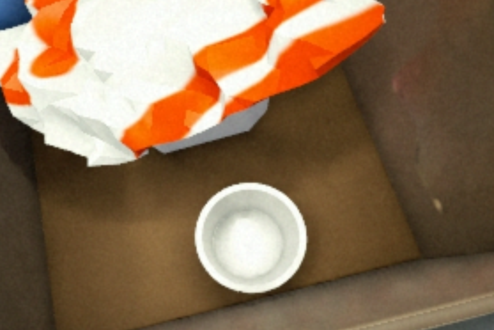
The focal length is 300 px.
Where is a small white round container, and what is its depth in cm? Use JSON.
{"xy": [245, 217], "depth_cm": 29.1}
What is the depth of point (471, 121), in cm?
19.4
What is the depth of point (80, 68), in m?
0.20
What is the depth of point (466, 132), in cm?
20.0
